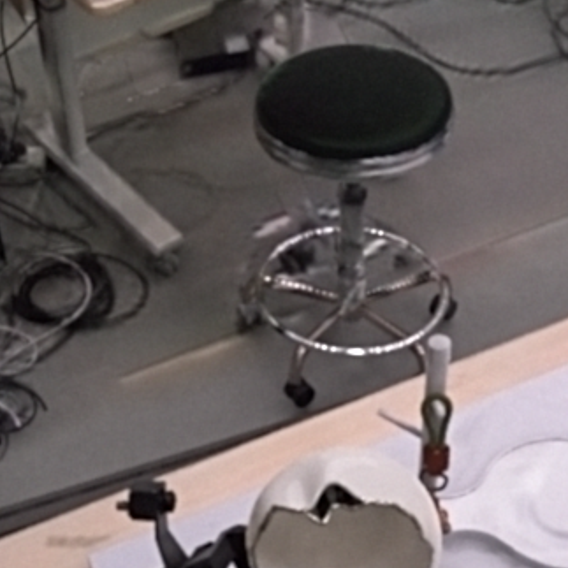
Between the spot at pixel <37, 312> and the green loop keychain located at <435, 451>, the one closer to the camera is the green loop keychain located at <435, 451>.
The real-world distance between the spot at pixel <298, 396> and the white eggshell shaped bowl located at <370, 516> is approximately 1.27 m.
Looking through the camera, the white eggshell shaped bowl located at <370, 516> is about 0.98 m away.
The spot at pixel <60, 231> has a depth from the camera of 2.67 m.
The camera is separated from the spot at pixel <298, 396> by 2.25 m.
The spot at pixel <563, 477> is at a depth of 1.34 m.
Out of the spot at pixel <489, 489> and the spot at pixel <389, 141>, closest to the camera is the spot at pixel <489, 489>.
